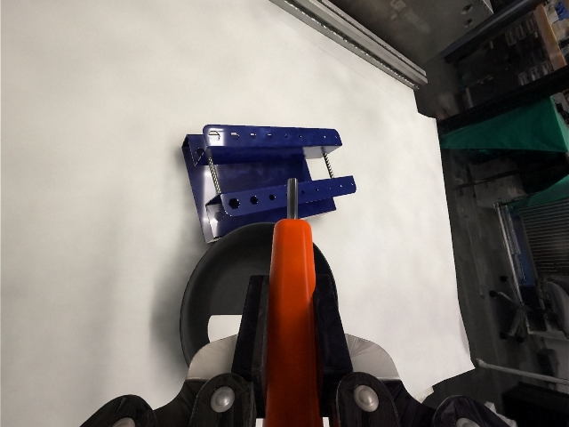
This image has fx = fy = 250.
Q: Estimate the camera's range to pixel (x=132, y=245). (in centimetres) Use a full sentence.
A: Pixel (x=132, y=245) has a depth from the camera of 25.5 centimetres.
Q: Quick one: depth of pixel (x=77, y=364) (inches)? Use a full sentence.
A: The range from the camera to pixel (x=77, y=364) is 8.1 inches.
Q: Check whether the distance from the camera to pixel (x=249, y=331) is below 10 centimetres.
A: Yes
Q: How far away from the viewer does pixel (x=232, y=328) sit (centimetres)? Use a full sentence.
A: The camera is separated from pixel (x=232, y=328) by 28.2 centimetres.
